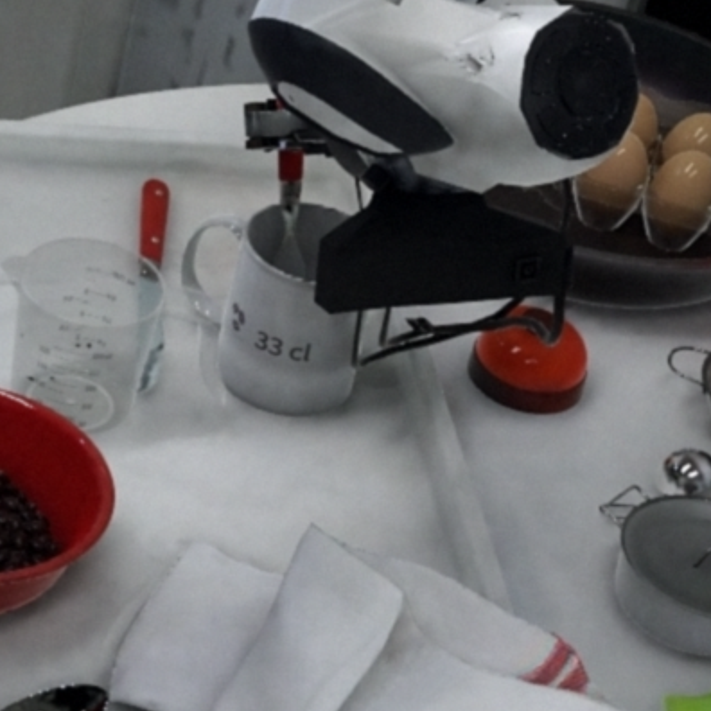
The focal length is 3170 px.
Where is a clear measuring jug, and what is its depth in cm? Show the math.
Pixel: (92, 309)
Endpoints: (103, 240), (124, 419)
Apparent span = √((124 - 103)² + (419 - 240)²) = 180 px
Physical span ≈ 10.1 cm
Depth = focal length × physical span / apparent span = 3170 × 10.1 / 180 = 177.9 cm
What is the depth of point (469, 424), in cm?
184.3
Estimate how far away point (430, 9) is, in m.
1.464
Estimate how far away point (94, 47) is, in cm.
270.3
